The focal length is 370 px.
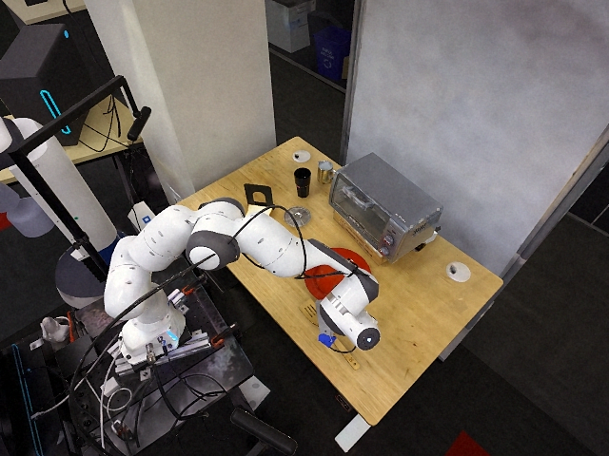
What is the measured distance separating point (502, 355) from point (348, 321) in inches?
59.58

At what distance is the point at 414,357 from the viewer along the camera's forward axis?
4.069 ft

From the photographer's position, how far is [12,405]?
109.2cm

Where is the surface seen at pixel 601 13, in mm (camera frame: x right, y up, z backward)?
(777, 560, -970)

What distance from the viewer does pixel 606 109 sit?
106.9 centimetres

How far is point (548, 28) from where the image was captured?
107.4cm

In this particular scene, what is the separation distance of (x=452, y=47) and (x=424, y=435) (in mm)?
1719

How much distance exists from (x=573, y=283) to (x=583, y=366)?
0.545m

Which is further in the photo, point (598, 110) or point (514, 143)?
point (514, 143)

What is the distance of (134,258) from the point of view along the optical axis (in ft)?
3.073

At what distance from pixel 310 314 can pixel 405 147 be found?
903 mm

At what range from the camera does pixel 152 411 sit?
119.4 cm

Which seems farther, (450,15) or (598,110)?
(450,15)

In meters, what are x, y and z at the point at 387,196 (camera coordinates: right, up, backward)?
(0.306, 0.117, -1.366)

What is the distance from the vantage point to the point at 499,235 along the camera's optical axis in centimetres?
157.7

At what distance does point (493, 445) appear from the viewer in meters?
1.772

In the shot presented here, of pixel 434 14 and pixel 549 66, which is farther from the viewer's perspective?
pixel 434 14
